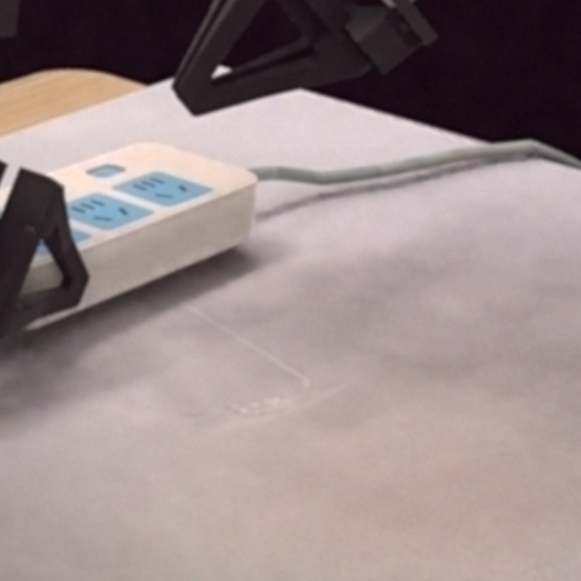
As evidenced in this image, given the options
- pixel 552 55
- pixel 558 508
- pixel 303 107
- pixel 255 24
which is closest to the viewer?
pixel 558 508

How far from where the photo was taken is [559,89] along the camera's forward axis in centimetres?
208.0

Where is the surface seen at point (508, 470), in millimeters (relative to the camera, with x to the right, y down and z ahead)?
(84, 69, 910)

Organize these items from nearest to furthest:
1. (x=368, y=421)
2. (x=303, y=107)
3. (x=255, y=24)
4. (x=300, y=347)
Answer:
1. (x=368, y=421)
2. (x=300, y=347)
3. (x=303, y=107)
4. (x=255, y=24)

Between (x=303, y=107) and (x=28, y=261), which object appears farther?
(x=303, y=107)

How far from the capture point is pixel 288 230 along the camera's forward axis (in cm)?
112.7

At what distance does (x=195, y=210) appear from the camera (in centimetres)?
104.4

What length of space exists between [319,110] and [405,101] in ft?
3.081

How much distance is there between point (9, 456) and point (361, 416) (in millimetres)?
145

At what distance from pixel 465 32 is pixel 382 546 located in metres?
1.346

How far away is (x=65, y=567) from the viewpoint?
0.816m

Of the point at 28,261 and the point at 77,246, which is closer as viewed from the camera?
the point at 28,261

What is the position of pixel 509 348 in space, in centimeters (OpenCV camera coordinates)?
(9.5, 2.5, 101.7)

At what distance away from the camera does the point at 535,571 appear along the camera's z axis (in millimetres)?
838

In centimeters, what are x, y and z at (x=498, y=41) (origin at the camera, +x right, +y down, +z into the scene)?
(18.6, -22.2, 210.9)

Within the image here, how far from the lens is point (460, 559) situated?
842mm

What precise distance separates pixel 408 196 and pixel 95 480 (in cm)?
35.3

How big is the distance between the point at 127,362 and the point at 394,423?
0.117m

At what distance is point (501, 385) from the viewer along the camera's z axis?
982mm

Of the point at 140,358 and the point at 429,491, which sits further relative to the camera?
the point at 140,358

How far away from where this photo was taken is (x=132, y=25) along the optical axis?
236.7cm

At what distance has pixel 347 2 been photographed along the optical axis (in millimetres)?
1025

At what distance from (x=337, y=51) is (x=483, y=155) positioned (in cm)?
25.0
